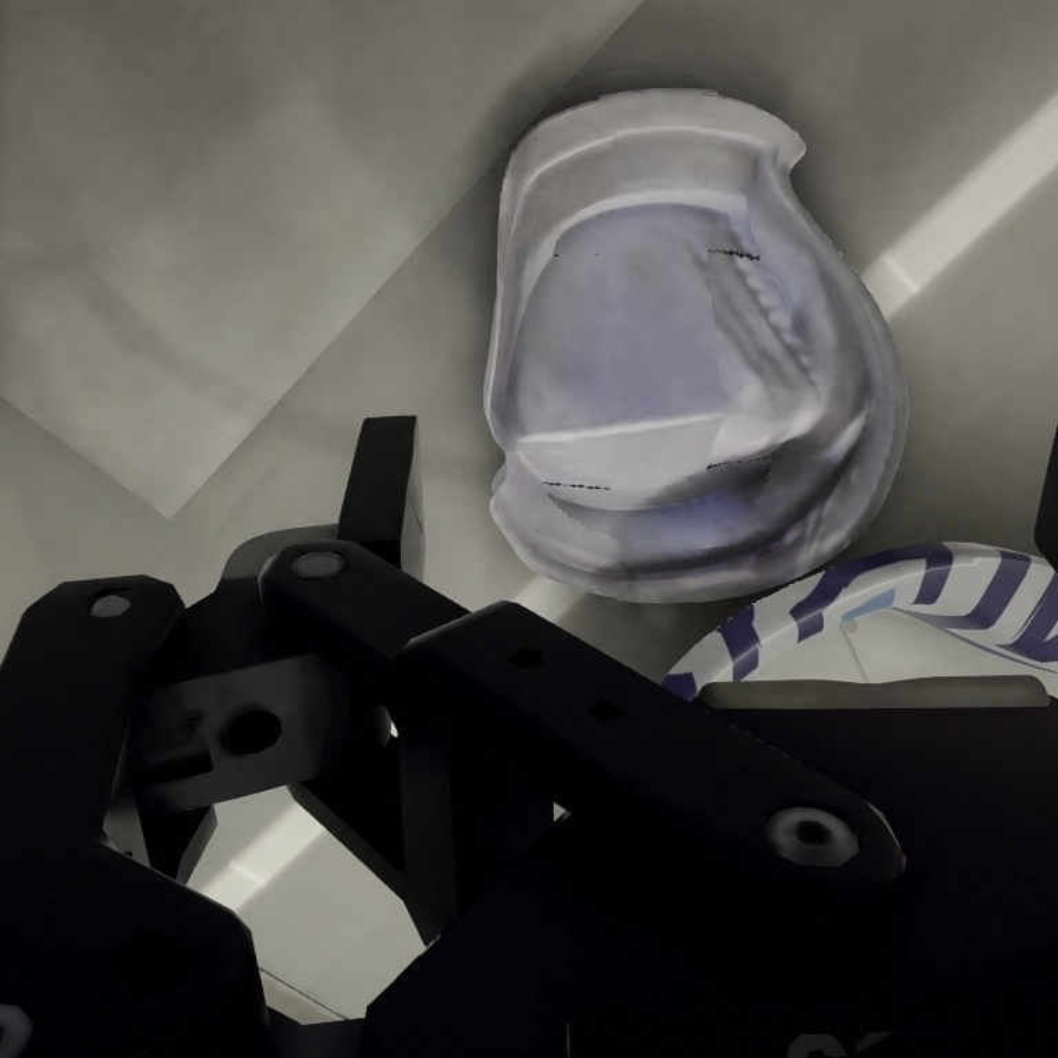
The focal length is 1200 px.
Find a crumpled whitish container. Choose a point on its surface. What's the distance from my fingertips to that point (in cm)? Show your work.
Where the fingertips would meet: pixel (717, 441), depth ≈ 17.4 cm
Crumpled whitish container: pixel (575, 358), depth ≈ 20.1 cm
Ahead = object depth - fingertip depth = 20.1 - 17.4 = 2.7 cm
Right of the fingertips ≈ -2.0 cm
Down from the fingertips ≈ -1.6 cm
Total distance = √(ahead² + right² + down²) = √(2.7² + (-2.0)² + (-1.6)²) = 3.7 cm
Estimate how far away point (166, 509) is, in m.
0.23
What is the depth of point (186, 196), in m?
0.20
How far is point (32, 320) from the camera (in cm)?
20.8
